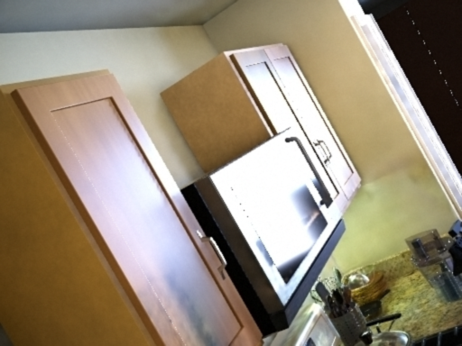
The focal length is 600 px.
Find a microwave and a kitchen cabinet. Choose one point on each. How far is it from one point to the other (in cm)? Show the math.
Microwave: at (271, 246), depth ≈ 151.3 cm
Kitchen cabinet: at (304, 95), depth ≈ 269.2 cm
Gap in the image plane ≈ 58.1 cm
Depth gap = 269.2 − 151.3 = 117.9 cm
Straight-line distance = √(gap in the image plane² + depth gap²) = √(58.1² + 117.9²) = 131.4 cm
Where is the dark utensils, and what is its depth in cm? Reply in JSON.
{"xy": [338, 302], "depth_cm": 220.0}
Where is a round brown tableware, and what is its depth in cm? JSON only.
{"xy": [380, 286], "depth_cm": 273.2}
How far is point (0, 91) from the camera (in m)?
1.091
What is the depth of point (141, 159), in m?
1.347
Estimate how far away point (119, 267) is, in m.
1.111
